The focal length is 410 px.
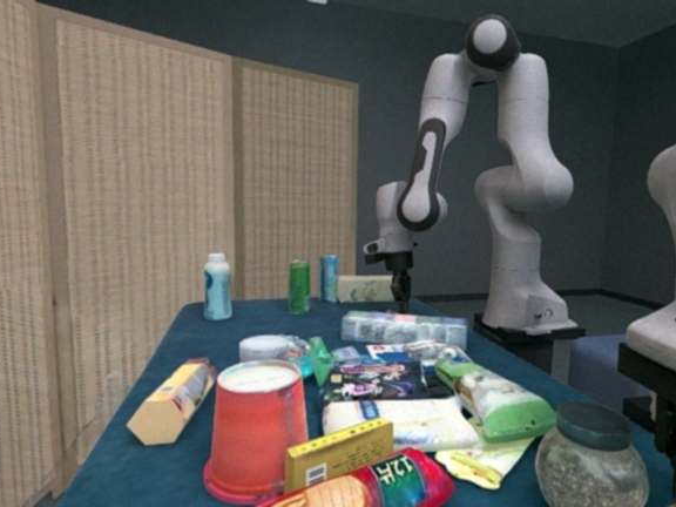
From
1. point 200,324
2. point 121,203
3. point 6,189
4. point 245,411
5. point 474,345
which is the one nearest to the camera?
point 245,411

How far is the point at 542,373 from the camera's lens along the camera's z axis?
0.728 meters

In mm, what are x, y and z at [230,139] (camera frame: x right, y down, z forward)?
(-462, -503, 1879)

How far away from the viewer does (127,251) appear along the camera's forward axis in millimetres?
1678

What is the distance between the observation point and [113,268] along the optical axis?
165.5 centimetres

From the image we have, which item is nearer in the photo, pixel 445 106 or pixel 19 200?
pixel 445 106

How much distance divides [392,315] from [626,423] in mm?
601

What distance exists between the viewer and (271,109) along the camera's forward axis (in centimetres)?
195.6

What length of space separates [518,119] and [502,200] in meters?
0.183

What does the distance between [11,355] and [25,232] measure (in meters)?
0.382

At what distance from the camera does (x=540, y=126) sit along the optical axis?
2.911 feet

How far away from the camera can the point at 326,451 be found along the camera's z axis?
420 mm

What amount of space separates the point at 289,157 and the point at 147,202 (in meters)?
0.656

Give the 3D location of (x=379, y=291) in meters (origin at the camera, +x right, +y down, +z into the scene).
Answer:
(0.137, 0.121, 1.305)

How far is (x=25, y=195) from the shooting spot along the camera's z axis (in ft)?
4.675

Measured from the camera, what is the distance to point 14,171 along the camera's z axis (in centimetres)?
138.3

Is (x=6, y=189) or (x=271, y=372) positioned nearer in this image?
(x=271, y=372)

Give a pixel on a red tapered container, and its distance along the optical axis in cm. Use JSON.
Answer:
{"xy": [232, 468], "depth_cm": 43.0}
